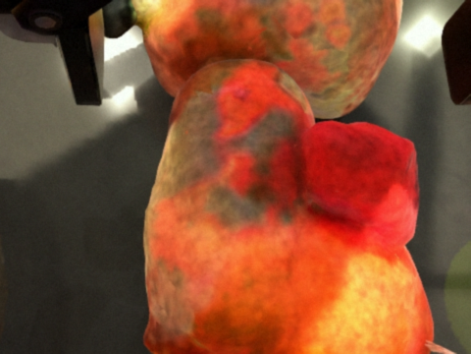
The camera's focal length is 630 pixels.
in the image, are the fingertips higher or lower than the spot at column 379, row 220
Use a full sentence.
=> The fingertips are higher in the image.
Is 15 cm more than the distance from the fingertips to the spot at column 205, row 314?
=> yes
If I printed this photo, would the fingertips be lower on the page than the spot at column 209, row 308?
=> No.
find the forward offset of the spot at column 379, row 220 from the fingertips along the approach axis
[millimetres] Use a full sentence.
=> The remaining forward travel before the fingers are even with the spot at column 379, row 220 is 12 mm.
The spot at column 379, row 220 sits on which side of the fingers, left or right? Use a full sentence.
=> Aligning the TCP with the spot at column 379, row 220 requires a shift to the right.
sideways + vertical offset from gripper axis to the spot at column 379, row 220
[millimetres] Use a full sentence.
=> Aligning the claw with the spot at column 379, row 220 in gripper coordinates takes 31 mm right and 33 mm down.
